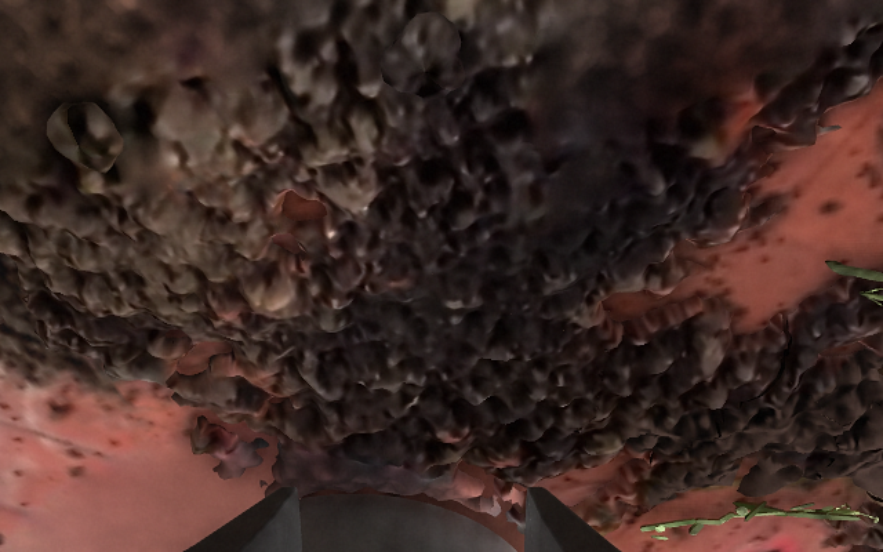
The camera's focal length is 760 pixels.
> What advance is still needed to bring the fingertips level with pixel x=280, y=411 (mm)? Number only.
120
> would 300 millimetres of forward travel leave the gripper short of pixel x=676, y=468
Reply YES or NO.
NO
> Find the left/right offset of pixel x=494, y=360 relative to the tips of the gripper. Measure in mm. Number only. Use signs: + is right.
22
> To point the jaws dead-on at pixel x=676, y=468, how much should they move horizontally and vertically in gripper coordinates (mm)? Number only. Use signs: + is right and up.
88, -71
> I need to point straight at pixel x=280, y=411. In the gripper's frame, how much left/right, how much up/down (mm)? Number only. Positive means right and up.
-50, -48
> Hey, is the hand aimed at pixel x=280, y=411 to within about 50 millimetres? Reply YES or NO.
NO
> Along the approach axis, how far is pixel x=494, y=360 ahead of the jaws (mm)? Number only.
109
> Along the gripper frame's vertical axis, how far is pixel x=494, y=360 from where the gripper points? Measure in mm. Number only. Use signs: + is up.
-23
